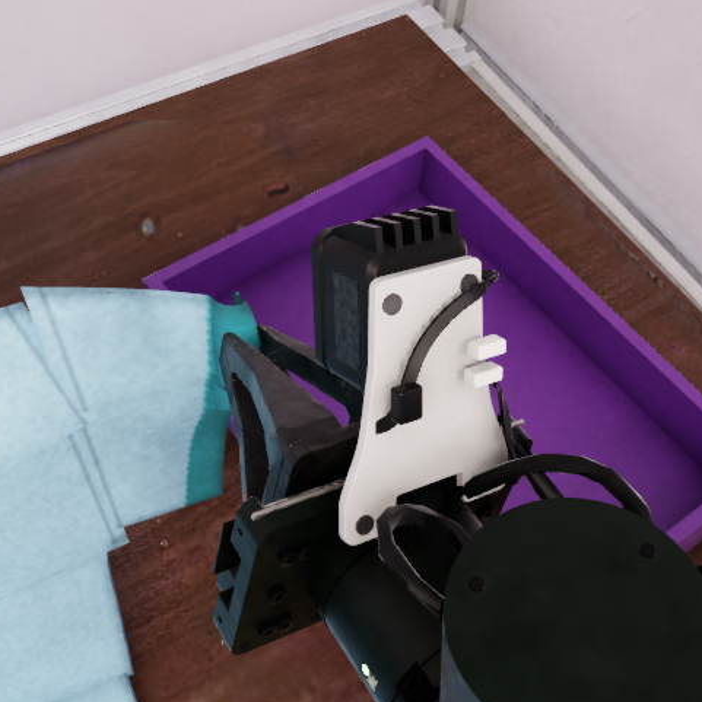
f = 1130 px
**Question:** From the camera, how far is pixel (143, 597)?
**Answer:** The camera is 56.8 cm from pixel (143, 597).

**Question:** pixel (178, 34) further than 200 cm from cam
**Answer:** no

**Question:** I'm trying to tell which is farther from the camera, pixel (121, 22) or pixel (429, 294).
**Answer:** Looks like pixel (121, 22).

**Question:** Could you estimate how far pixel (521, 403) is from the camera?
**Answer:** The depth is 64.8 cm.

